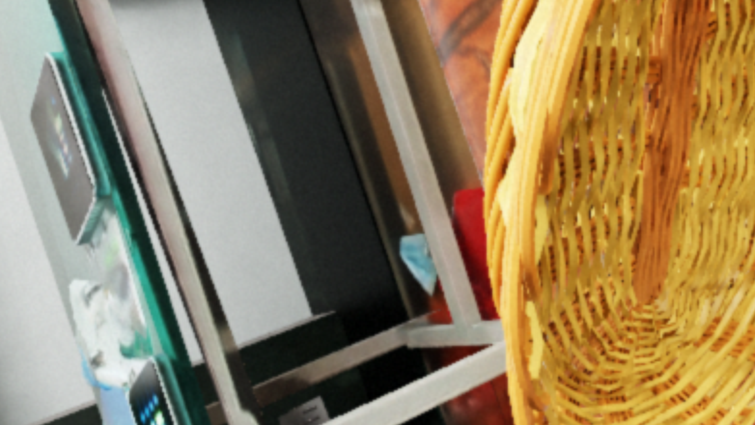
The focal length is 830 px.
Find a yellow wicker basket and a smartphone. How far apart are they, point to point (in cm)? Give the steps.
Yellow wicker basket: at (659, 311), depth ≈ 23.6 cm
Smartphone: at (83, 174), depth ≈ 97.9 cm
Gap across the image ≈ 47.4 cm
Depth gap = 97.9 − 23.6 = 74.3 cm
Total distance = √(gap across the image² + depth gap²) = √(47.4² + 74.3²) = 88.1 cm
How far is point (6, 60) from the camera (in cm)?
128.2
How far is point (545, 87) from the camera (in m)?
0.133
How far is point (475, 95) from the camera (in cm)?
38.4
